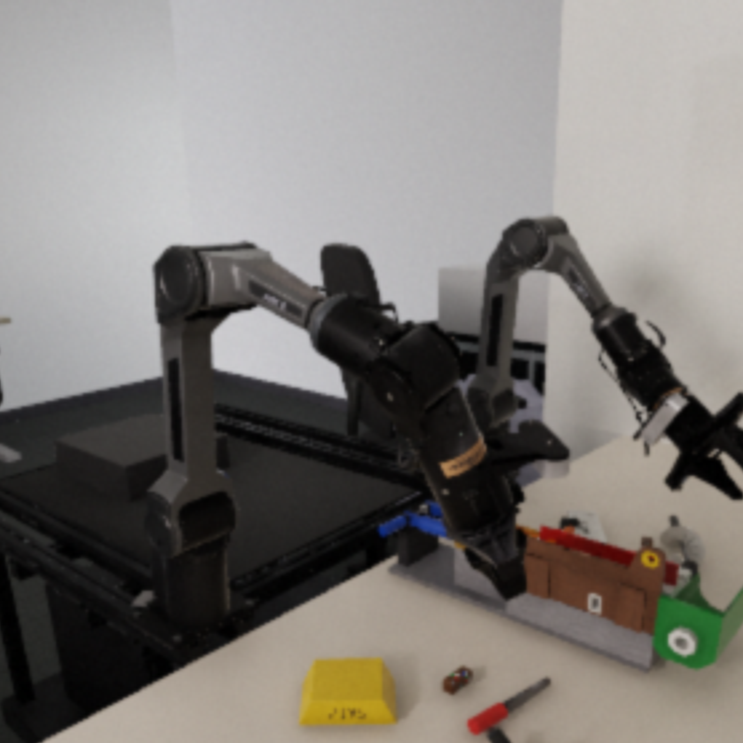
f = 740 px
> Let me know whether the skip exceeds 200 millimeters in width. (Y/N)
N
> Tell me the distance from the viewpoint to the skip.
about 768 millimeters
